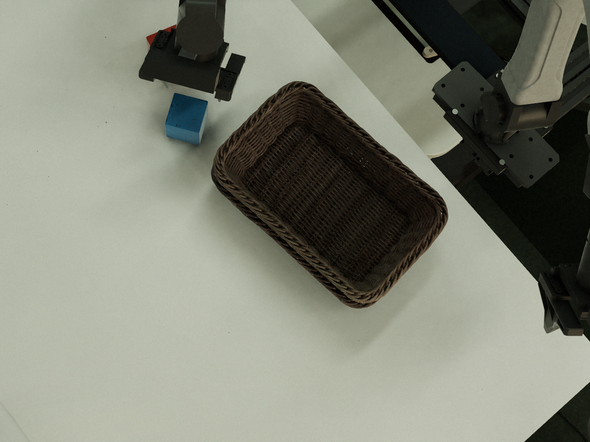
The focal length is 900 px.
Give me the longest visible dimension of the dark brown wicker basket at (231, 180). (in meters)
Answer:
0.30 metres
Where along the depth axis is the blue cube at (187, 125), counting from the camera (meters)?
Answer:
1.28 metres
